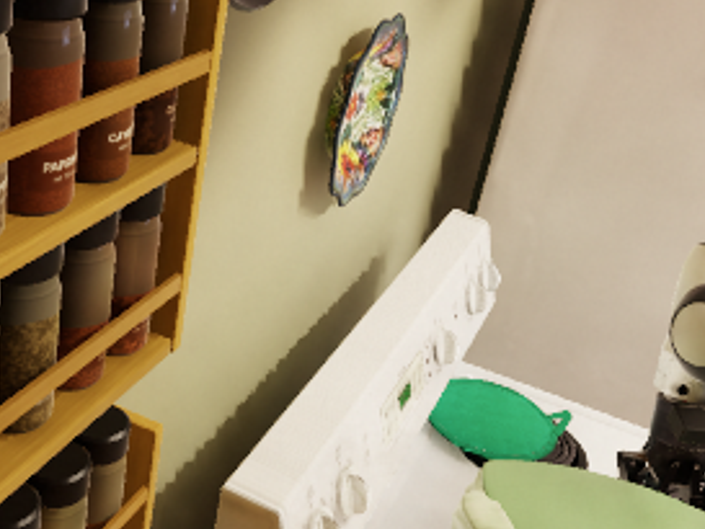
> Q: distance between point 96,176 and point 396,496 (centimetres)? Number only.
90.3
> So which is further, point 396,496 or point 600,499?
point 396,496
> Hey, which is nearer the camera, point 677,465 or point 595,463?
point 677,465
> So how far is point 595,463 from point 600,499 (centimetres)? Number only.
49.6
